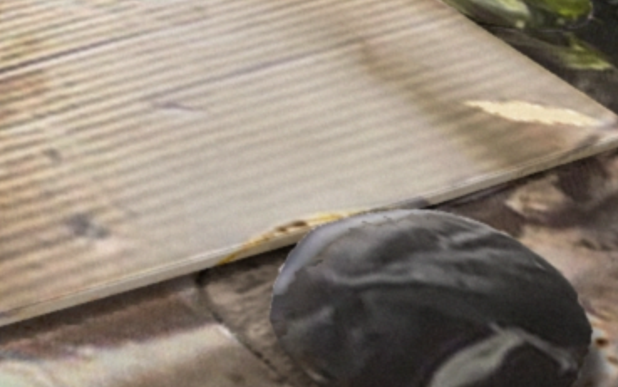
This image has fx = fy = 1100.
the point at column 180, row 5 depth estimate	63.4 cm
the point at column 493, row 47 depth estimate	54.6 cm
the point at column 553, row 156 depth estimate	45.8 cm
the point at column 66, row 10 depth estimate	64.9 cm
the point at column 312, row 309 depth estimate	36.8 cm
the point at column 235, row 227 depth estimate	44.1 cm
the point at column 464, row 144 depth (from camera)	47.4 cm
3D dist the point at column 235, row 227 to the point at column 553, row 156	13.6 cm
